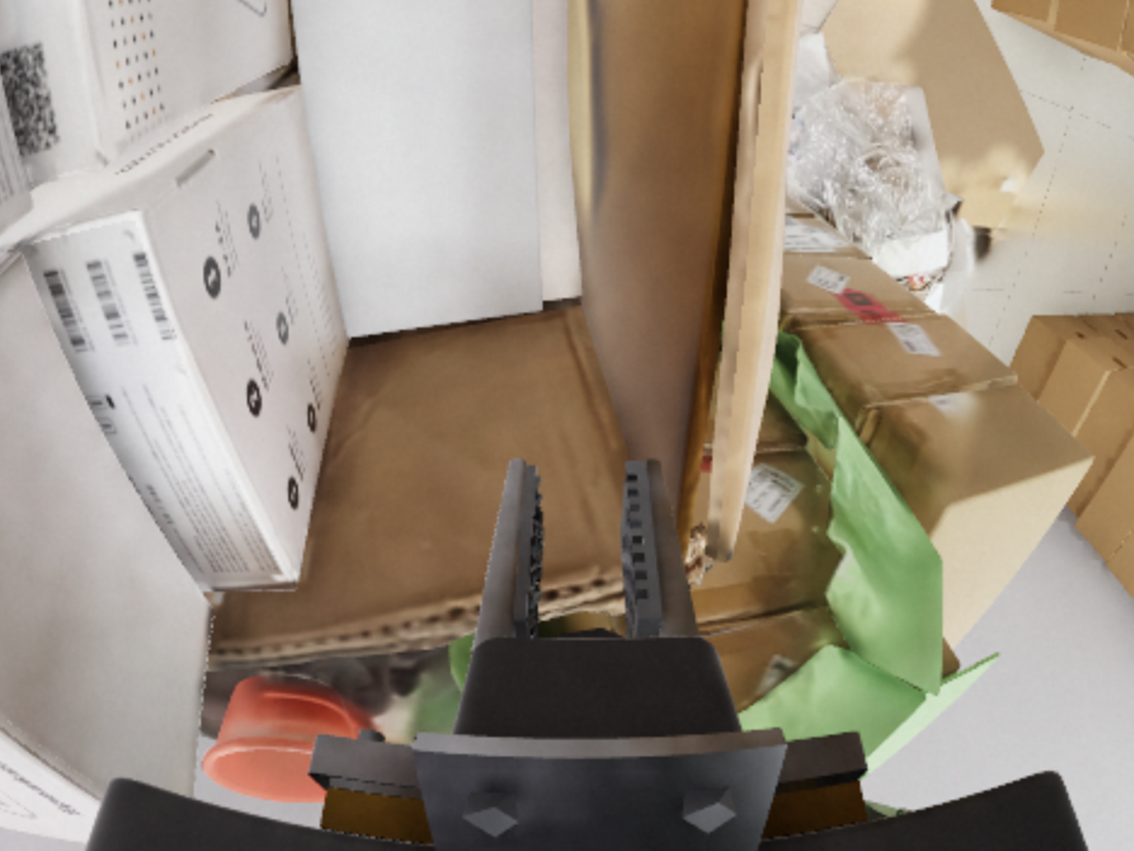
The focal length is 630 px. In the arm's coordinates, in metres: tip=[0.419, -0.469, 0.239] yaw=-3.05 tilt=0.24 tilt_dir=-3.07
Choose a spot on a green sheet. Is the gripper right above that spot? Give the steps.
Green sheet: at (871, 609)
Where the gripper would land: (487, 212)
Gap right in the picture ~ 0.241 m
Gap up in the picture ~ -0.280 m
Picture right, in the arm's axes = (cos(yaw), sin(yaw)) = (cos(-3.05), sin(-3.05)) = (-0.996, -0.091)
Picture up, in the arm's axes = (-sin(yaw), cos(yaw)) = (0.091, -0.996)
Move = gap right * picture right + gap up * picture up = 0.241 * (-0.996, -0.091) + (-0.280) * (0.091, -0.996) = (-0.266, 0.257) m
New position = tip + move = (0.419, -0.469) + (-0.266, 0.257) = (0.153, -0.212) m
Length of the move = sqrt((-0.266)**2 + 0.257**2) = 0.370 m
Lined up (within 0.02 m)? 0.370 >= 0.02, so no
